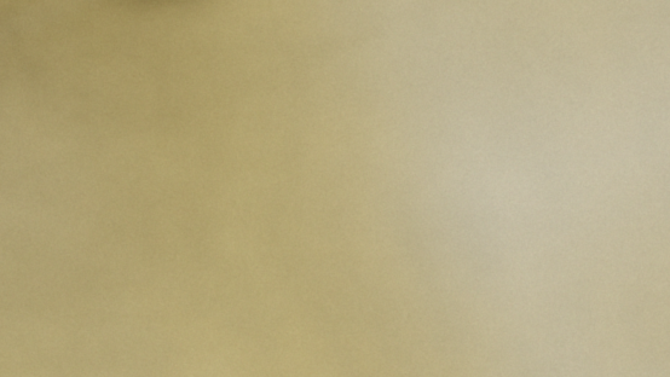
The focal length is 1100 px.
Pixel (287,3) closer than 200mm to the lens?
Options: Yes | No
=> Yes
Depth to pixel (648,114), please.
Options: 238mm | 426mm | 762mm | 133mm
=> 133mm
Give me the range from the camera to pixel (82,18).
Options: 124mm | 69mm
=> 124mm
How much distance separates the camera from pixel (382,357)?
Options: 147mm | 82mm | 46mm | 26mm
=> 147mm
how far between pixel (194,294) and pixel (82,18)
Options: 18mm | 4mm | 39mm | 9mm
=> 39mm
